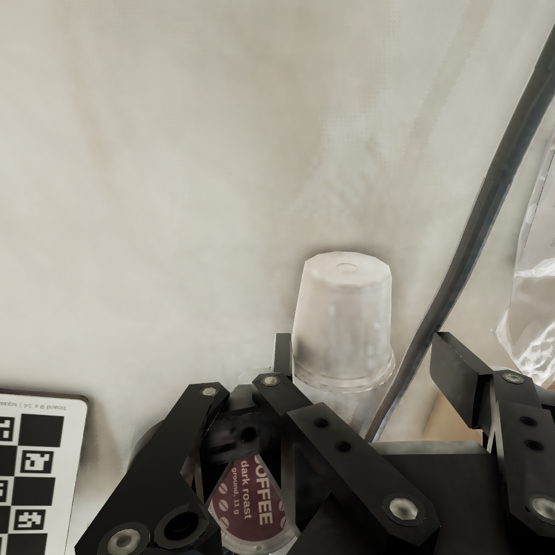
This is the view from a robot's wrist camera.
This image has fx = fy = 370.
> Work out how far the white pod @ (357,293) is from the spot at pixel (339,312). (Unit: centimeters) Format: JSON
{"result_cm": 1.0}
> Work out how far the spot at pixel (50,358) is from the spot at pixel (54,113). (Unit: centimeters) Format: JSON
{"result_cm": 11.9}
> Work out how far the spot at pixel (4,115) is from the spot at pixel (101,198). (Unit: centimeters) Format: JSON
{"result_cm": 3.8}
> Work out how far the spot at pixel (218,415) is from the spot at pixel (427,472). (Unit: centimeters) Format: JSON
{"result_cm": 5.7}
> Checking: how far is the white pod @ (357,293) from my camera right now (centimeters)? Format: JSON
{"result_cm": 13.8}
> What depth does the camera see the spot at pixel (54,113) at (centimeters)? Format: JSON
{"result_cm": 12.4}
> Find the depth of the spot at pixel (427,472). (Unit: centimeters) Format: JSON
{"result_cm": 8.3}
